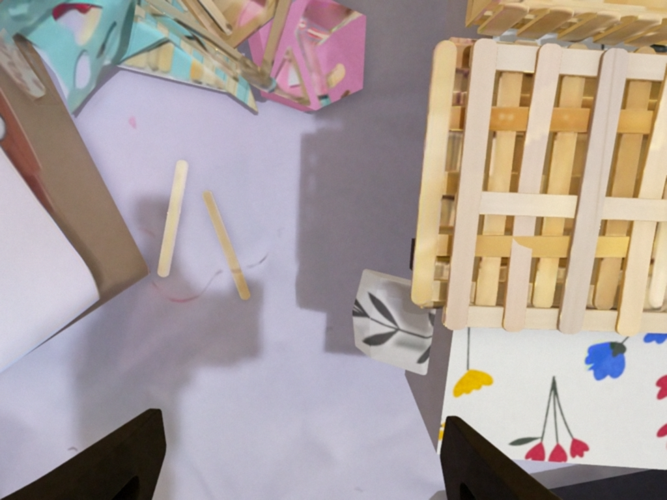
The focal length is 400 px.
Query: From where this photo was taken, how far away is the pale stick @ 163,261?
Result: ~14.2 in
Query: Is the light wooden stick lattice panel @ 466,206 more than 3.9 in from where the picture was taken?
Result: yes
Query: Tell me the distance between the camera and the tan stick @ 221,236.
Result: ~14.1 in
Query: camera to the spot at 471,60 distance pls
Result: ~5.9 in
